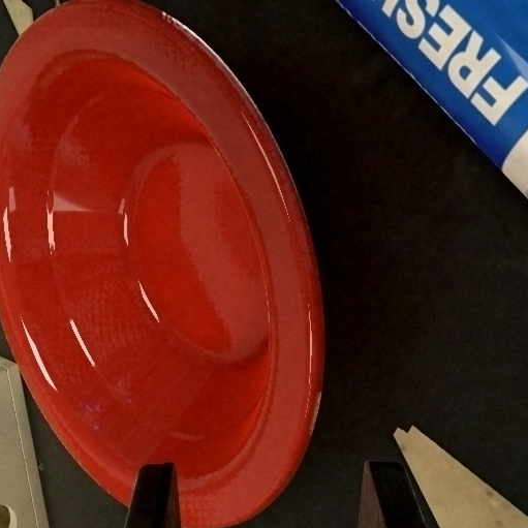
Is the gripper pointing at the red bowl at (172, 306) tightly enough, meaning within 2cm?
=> No.
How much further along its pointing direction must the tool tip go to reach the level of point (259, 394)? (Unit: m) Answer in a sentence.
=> In the pointing direction, the distance still to close between the jaws and point (259, 394) is 0.09m.
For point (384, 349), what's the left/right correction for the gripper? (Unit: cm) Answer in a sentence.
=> The TCP must translate sideways to align with point (384, 349), by 4cm to the right.
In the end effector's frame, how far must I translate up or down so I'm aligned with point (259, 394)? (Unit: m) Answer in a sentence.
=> The up/down offset of point (259, 394) from the tool axis, in the gripper's own frame, is 0.03m down.
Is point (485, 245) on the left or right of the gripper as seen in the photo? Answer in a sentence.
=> Compared with the jaws, point (485, 245) is off to the right.
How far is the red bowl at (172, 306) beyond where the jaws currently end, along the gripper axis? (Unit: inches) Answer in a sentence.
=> In the gripper's forward direction, the gap from the tips to the red bowl at (172, 306) measures 6in.
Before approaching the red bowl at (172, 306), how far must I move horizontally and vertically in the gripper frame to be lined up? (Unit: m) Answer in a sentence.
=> The alignment correction needed for the red bowl at (172, 306) in gripper coordinates is 0.04m to the left and 0.03m down.
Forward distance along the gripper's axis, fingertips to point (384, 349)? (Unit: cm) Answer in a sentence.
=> Ignoring sideways offset, point (384, 349) is ahead of the fingertips along the tool axis by 9cm.
